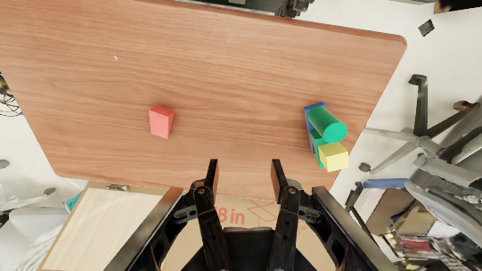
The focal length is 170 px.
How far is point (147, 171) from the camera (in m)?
0.35
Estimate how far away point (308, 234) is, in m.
0.40
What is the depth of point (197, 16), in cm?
21.8
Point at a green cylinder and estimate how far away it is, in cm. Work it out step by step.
Location: (319, 117)
Endpoints: (311, 109), (342, 139)
Apparent size = √((342 − 311)² + (139 − 109)²) = 43 px
Real size ≈ 6.3 cm
Distance = focal length × real size ÷ apparent size = 170 × 6.3 ÷ 43 = 24.9 cm
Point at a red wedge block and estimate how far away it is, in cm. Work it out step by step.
Location: (159, 121)
Endpoints: (149, 118), (170, 124)
Apparent size = √((170 − 149)² + (124 − 118)²) = 22 px
Real size ≈ 3.4 cm
Distance = focal length × real size ÷ apparent size = 170 × 3.4 ÷ 22 = 26.3 cm
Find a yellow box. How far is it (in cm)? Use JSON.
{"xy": [339, 157], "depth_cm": 22.8}
